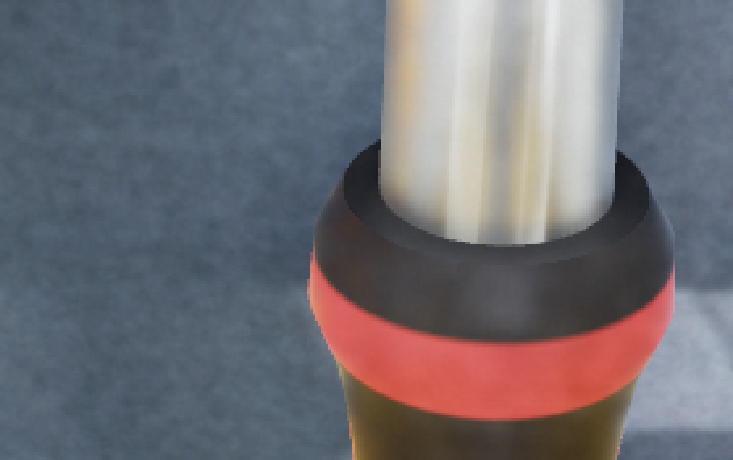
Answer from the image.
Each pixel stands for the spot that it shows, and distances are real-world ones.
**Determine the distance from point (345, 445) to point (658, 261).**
Best guess: 0.063m.

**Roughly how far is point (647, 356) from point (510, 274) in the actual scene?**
approx 0.008m

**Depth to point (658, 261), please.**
It's roughly 0.068m from the lens.

